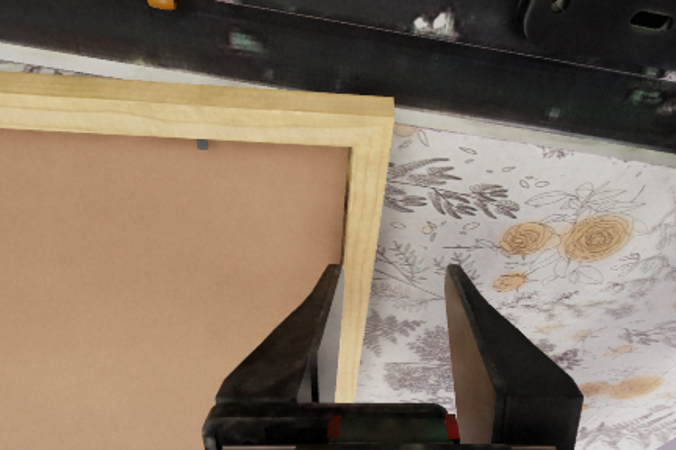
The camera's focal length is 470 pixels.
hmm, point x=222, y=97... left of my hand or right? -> left
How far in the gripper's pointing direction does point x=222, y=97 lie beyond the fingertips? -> about 13 millimetres
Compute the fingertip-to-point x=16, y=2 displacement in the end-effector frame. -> left 140 millimetres / up 112 millimetres / forward 19 millimetres
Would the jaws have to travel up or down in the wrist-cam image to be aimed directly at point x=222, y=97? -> up
